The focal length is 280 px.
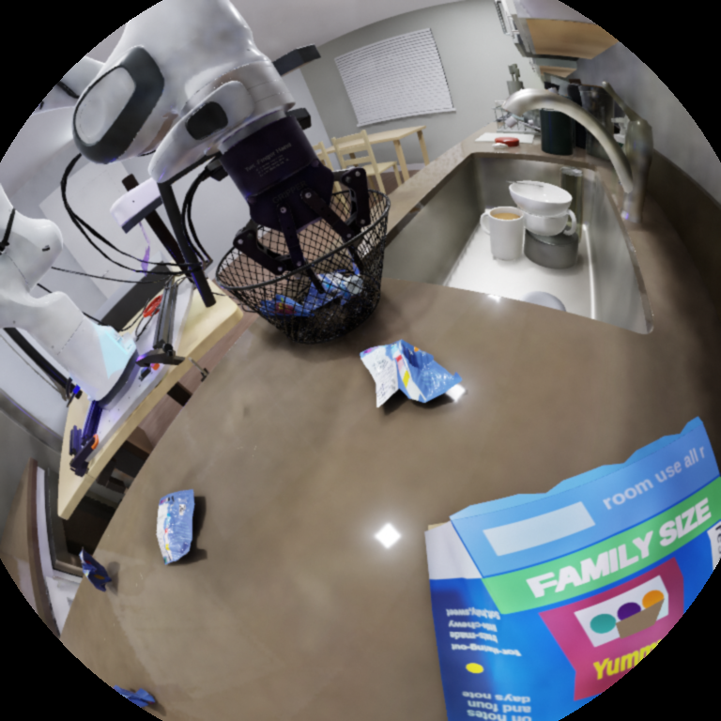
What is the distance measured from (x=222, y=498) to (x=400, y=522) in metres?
0.162

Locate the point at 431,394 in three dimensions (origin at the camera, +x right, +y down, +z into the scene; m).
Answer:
(0.054, 0.026, 0.212)

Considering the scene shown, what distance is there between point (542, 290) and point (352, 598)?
65.6 centimetres

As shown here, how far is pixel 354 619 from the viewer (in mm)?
132

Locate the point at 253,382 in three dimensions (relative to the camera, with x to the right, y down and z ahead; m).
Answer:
(-0.119, 0.025, 0.300)

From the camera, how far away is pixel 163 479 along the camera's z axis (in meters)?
0.251

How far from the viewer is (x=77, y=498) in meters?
0.356

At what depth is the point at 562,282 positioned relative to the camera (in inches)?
20.97

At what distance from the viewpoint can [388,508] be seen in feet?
0.586

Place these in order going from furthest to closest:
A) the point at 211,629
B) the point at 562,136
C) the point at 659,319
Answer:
the point at 562,136, the point at 659,319, the point at 211,629

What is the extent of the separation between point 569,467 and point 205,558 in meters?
0.303

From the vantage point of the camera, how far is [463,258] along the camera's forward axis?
0.684m

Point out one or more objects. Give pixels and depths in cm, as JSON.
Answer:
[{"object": "dark grey container", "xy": [538, 248], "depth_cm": 55.9}, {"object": "white cup", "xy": [501, 226], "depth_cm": 55.4}, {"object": "dark canister", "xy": [553, 130], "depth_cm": 48.4}, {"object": "black mesh basket", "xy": [364, 233], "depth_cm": 20.7}, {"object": "white bowl", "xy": [552, 196], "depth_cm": 53.1}]

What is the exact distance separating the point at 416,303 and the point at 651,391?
0.256 m

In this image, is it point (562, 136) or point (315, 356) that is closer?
point (315, 356)

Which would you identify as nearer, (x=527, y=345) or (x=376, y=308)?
(x=527, y=345)

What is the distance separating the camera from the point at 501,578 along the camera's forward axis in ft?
0.311

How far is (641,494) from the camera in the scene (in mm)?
84
